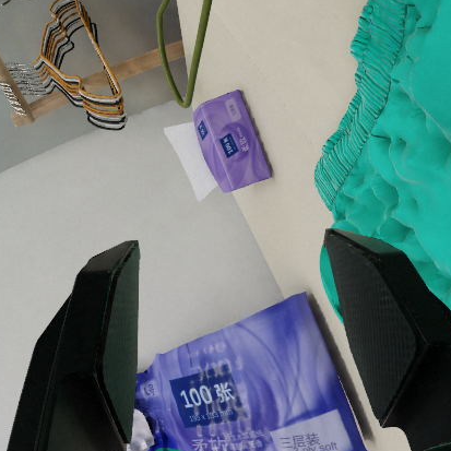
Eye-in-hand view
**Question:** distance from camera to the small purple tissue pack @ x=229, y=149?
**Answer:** 488 millimeters

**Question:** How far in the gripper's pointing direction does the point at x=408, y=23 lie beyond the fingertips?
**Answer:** 98 millimeters

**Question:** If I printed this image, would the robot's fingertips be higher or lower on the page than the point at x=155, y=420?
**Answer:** higher

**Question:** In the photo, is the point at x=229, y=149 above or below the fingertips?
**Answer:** above

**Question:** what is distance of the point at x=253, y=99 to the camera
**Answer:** 451 millimeters

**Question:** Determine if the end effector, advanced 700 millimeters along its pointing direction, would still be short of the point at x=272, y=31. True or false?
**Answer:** false

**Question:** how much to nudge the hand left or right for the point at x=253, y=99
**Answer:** 66 millimeters right

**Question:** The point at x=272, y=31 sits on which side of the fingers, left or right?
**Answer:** right

